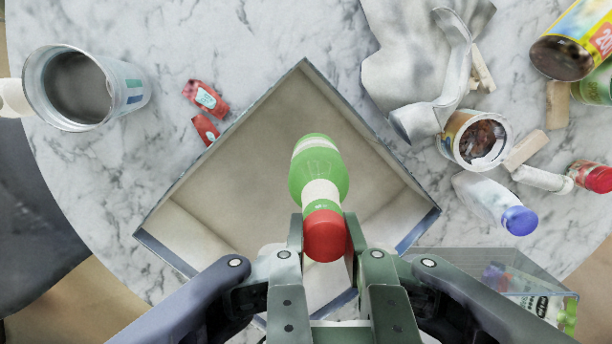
> Taking depth into account, what's the distance between the green bottle seen at (313, 167) and the white tube seen at (543, 177)?
about 45.8 cm
> For this photo, is the white tube seen at (543, 177) or the grey party cup seen at (62, 98) closer to the camera?
the grey party cup
> Looking at this photo, what's the depth of the green bottle seen at (313, 167)?
about 20.7 cm
> Of the spot at pixel (159, 247) and the small beige block seen at (514, 154), which sits deeper in the scene?
the small beige block seen at (514, 154)
